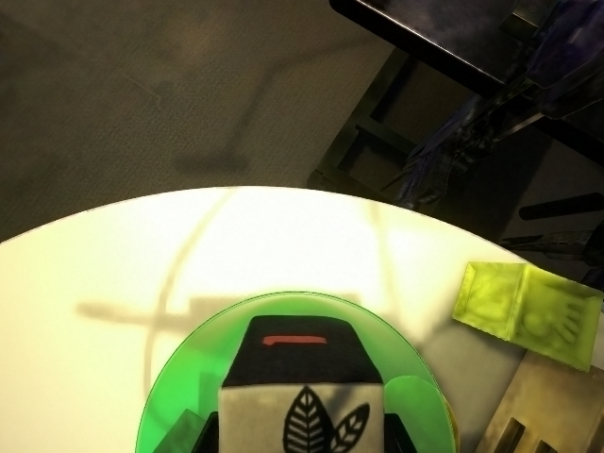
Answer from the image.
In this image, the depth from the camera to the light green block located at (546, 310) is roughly 14.1 cm.
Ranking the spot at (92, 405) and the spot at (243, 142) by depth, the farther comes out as the spot at (243, 142).
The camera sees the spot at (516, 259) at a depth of 19.7 cm.
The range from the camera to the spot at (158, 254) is 19.4 cm.
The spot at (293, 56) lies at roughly 104.1 cm from the camera.
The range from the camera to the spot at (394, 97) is 102.2 cm.
